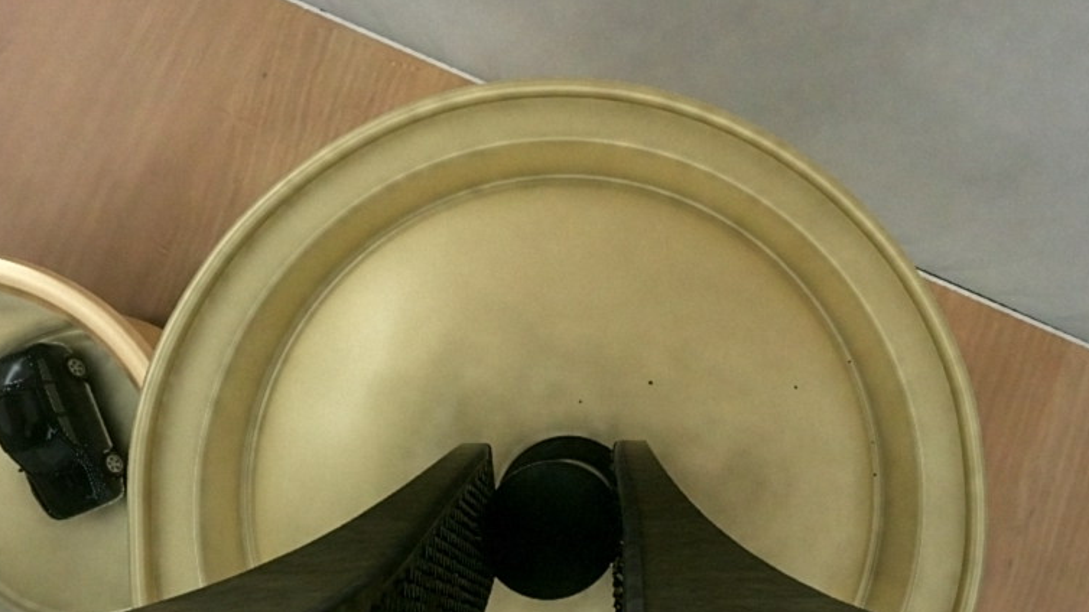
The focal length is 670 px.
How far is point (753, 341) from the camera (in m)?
0.137
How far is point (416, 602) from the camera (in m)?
0.078
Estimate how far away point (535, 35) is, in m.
0.214
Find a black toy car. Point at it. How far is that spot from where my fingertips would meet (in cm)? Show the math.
Where the fingertips would meet: pixel (557, 479), depth ≈ 11.9 cm
Black toy car: pixel (57, 413), depth ≈ 25.0 cm
Ahead = object depth - fingertip depth = 25.0 - 11.9 = 13.1 cm
Right of the fingertips ≈ -20.2 cm
Down from the fingertips ≈ 0.9 cm
Distance = √(ahead² + right² + down²) = √(13.1² + (-20.2)² + 0.9²) = 24.1 cm
